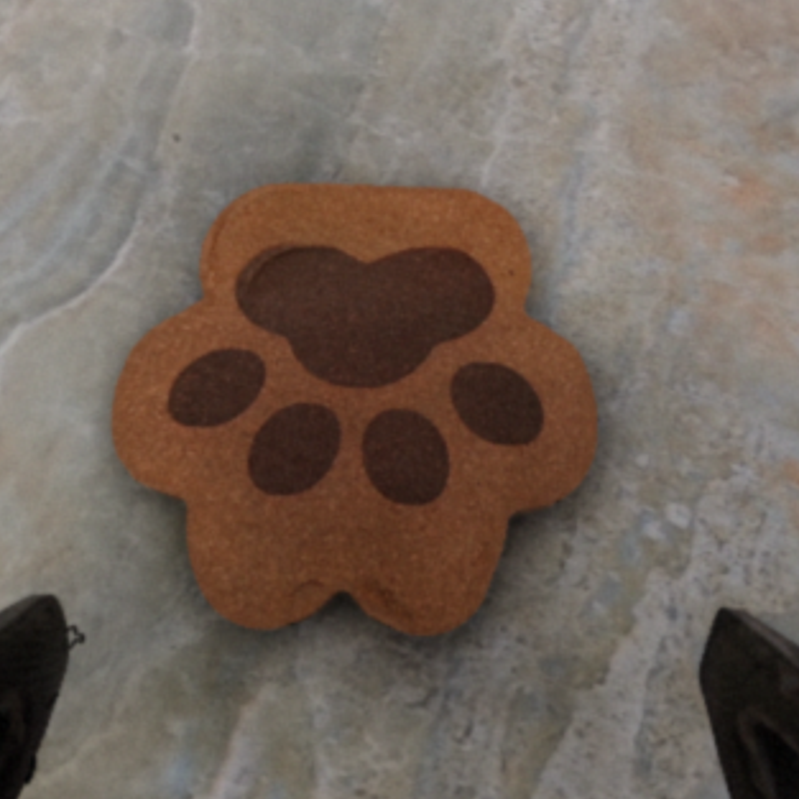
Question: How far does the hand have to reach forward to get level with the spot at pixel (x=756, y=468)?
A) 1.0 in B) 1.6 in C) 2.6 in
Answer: C)

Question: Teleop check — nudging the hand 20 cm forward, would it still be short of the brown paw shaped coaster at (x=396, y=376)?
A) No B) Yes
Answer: A)

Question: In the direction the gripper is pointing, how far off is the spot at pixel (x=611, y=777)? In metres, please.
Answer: 0.017 m

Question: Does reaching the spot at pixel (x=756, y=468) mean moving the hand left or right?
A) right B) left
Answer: A)

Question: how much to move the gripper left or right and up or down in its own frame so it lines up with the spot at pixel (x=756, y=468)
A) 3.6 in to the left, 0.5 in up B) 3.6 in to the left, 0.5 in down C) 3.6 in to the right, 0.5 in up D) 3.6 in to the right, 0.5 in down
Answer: D)

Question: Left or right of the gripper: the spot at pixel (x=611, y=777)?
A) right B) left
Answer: A)

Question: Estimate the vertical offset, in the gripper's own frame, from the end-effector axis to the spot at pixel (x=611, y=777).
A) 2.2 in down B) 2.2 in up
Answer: A)

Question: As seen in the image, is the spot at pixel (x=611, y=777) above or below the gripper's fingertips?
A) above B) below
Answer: B)

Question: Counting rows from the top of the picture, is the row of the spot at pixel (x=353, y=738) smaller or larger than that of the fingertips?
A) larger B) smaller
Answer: A)

